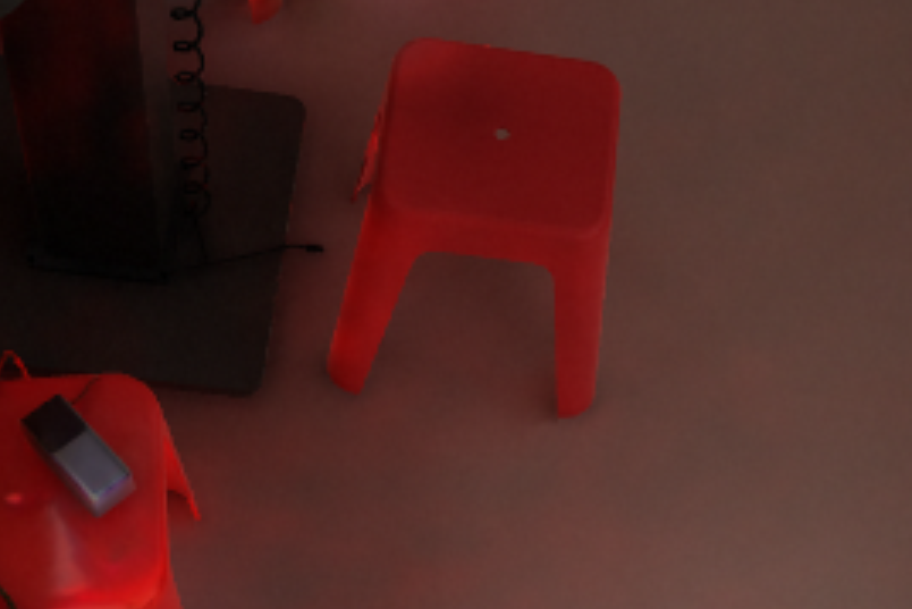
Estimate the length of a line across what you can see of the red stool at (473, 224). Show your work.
True size ≈ 30.6 cm
Opposite edges: (364, 212), (609, 240)
Size in the image = √((609 − 364)² + (240 − 212)²) = 247 px
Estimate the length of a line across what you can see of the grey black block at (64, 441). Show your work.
True size ≈ 13.8 cm
Opposite edges: (34, 408), (118, 500)
Size in the image = √((118 − 34)² + (500 − 408)²) = 125 px
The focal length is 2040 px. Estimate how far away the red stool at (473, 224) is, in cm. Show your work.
Distance from the camera = focal length × true size ÷ size in the image = 2040 × 30.6 ÷ 247 = 252.7 cm
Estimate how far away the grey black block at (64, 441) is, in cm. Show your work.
Distance from the camera = focal length × true size ÷ size in the image = 2040 × 13.8 ÷ 125 = 225.2 cm
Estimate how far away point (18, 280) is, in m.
2.805
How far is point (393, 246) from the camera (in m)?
2.565
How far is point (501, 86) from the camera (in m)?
2.619
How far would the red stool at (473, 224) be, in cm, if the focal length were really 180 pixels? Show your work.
Distance from the camera = focal length × true size ÷ size in the image = 180 × 30.6 ÷ 247 = 22.3 cm
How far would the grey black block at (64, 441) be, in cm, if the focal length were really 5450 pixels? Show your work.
Distance from the camera = focal length × true size ÷ size in the image = 5450 × 13.8 ÷ 125 = 601.7 cm
